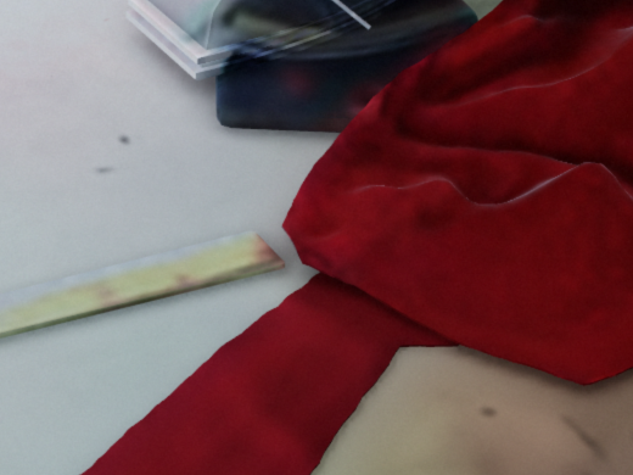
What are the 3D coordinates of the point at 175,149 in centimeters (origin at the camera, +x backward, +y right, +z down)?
(-81.5, -9.1, -5.8)

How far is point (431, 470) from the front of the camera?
62.1 cm

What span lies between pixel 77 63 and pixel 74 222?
0.606ft

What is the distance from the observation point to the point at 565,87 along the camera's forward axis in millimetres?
819

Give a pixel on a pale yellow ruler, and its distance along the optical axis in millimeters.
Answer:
[216, 252], 728 millimeters

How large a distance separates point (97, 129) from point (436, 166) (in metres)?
0.221

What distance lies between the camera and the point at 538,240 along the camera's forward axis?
722 mm

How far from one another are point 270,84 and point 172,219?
152mm

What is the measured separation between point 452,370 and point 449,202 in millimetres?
118

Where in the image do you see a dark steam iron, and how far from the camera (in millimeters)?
(185,3), 863 millimeters

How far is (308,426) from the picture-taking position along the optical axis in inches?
24.81

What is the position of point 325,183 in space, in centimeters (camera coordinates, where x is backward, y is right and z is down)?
(-76.5, 0.5, -3.3)

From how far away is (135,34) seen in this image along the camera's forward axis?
3.038 ft

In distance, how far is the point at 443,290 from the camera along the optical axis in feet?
2.340

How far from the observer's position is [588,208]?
72.4cm

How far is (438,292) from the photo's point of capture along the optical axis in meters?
0.712
